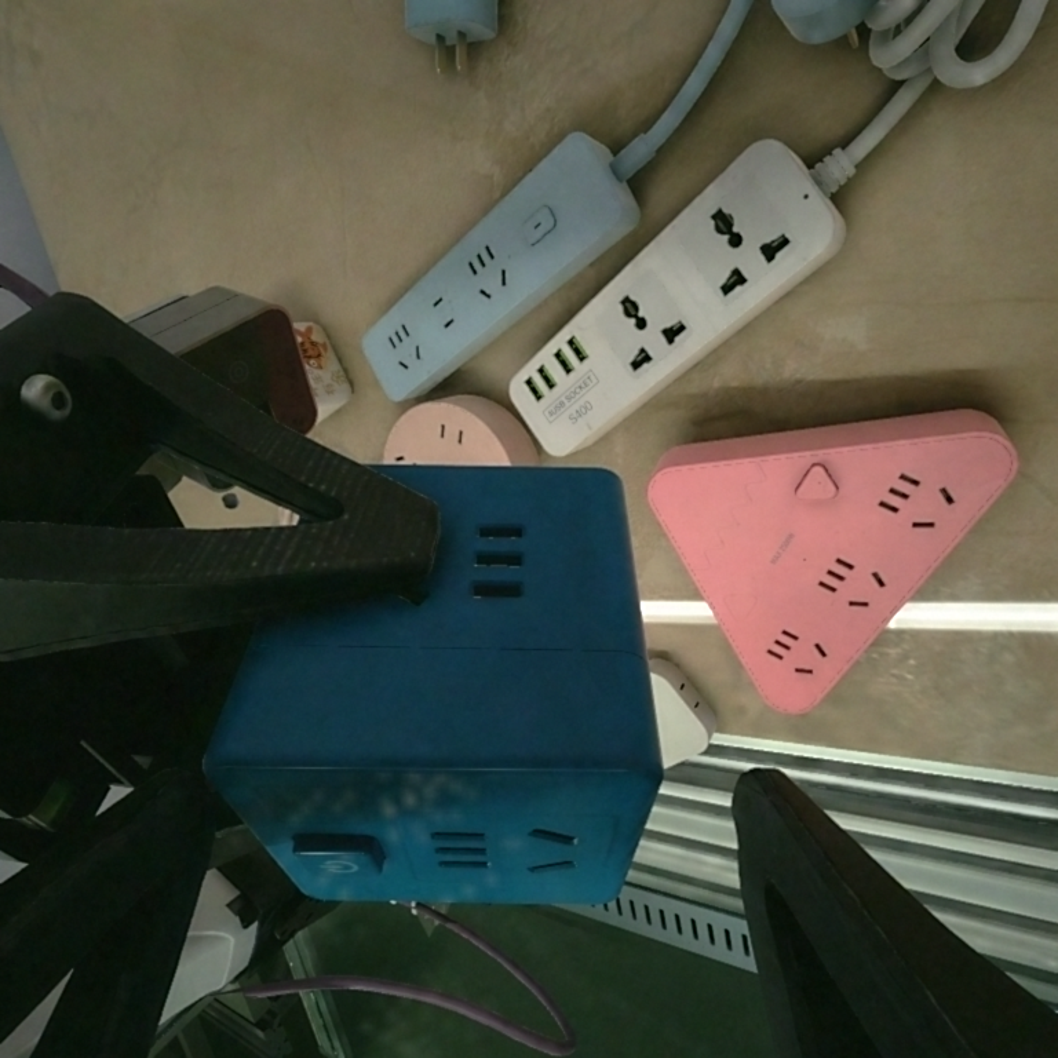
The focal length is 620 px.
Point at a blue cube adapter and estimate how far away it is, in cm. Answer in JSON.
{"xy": [374, 768], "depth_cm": 7.7}
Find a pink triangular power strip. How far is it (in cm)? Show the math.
Position in the image: (809, 555)
Opposite edges: (739, 438), (915, 592)
Apparent size = √((915 − 739)² + (592 − 438)²) = 234 px
True size ≈ 9.5 cm
Depth = focal length × true size ÷ apparent size = 620 × 9.5 ÷ 234 = 25.2 cm
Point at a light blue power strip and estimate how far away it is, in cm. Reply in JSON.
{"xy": [559, 243], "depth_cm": 28.9}
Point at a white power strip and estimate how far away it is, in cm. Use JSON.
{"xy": [761, 216], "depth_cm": 24.1}
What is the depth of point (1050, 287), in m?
0.227
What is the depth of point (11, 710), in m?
0.110
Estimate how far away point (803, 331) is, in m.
0.273
